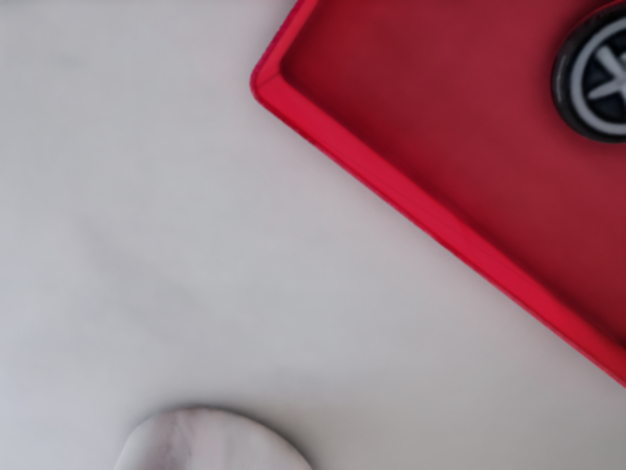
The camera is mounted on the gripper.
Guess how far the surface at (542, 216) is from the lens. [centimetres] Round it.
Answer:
21 cm.
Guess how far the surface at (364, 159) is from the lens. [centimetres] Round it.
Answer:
20 cm.
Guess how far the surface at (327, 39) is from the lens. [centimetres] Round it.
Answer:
20 cm.
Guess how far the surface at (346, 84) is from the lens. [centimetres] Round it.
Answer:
20 cm.
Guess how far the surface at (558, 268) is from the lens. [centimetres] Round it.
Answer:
22 cm.
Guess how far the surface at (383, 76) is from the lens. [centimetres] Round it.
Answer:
20 cm.
